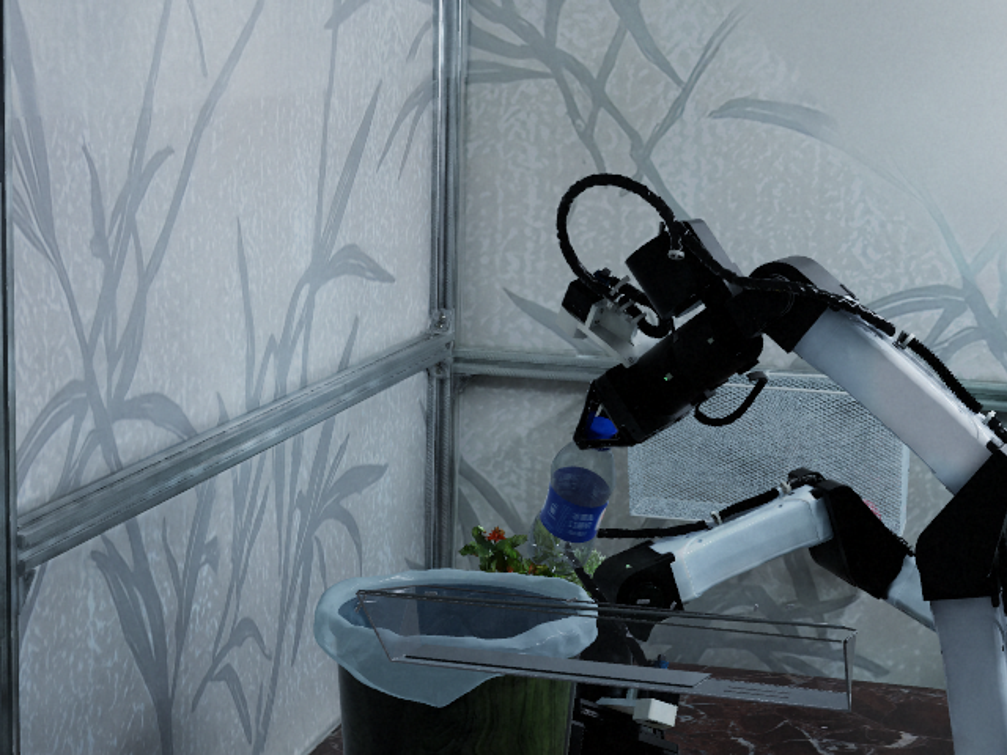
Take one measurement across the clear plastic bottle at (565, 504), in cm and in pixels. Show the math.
True span ≈ 5.3 cm
Opposite edges: (546, 498), (602, 517)
Span in the image = √((602 − 546)² + (517 − 498)²) = 59 px
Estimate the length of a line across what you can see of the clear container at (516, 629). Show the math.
True span ≈ 35.5 cm
Opposite edges: (355, 613), (852, 667)
Span in the image = √((852 − 355)² + (667 − 613)²) = 500 px
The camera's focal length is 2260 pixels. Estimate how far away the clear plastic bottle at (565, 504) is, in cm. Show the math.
Depth = focal length × true span ÷ span in the image = 2260 × 5.3 ÷ 59 = 203.0 cm
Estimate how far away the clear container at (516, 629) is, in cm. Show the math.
Depth = focal length × true span ÷ span in the image = 2260 × 35.5 ÷ 500 = 160.5 cm
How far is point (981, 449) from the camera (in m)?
1.794
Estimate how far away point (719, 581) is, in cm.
224.6
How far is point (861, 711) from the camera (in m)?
2.636
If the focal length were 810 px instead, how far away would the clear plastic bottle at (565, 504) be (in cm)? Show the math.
Depth = focal length × true span ÷ span in the image = 810 × 5.3 ÷ 59 = 72.8 cm
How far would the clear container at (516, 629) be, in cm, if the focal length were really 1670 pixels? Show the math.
Depth = focal length × true span ÷ span in the image = 1670 × 35.5 ÷ 500 = 118.6 cm
